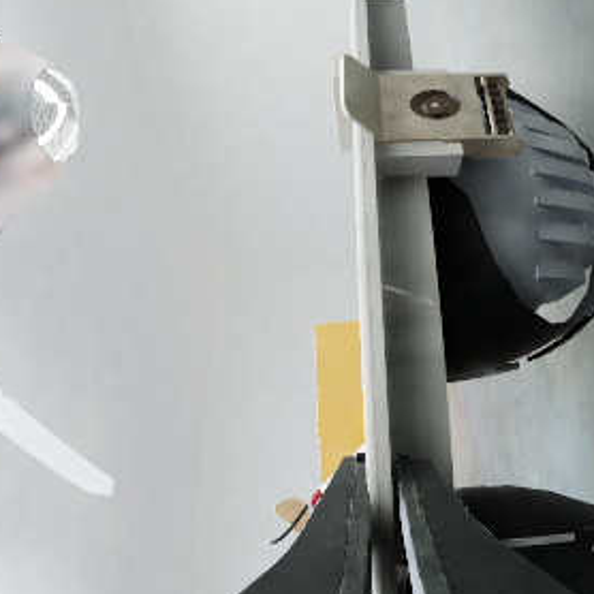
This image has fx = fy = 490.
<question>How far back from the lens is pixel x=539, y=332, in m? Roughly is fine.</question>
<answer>Approximately 0.12 m.</answer>
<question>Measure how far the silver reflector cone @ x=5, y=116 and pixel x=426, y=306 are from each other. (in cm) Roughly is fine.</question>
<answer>They're about 12 cm apart.</answer>
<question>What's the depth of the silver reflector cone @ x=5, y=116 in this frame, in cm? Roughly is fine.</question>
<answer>11 cm from the camera.</answer>
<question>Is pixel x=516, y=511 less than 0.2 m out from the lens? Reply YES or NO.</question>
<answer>YES</answer>
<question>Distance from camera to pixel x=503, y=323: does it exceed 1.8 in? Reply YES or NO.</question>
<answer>YES</answer>
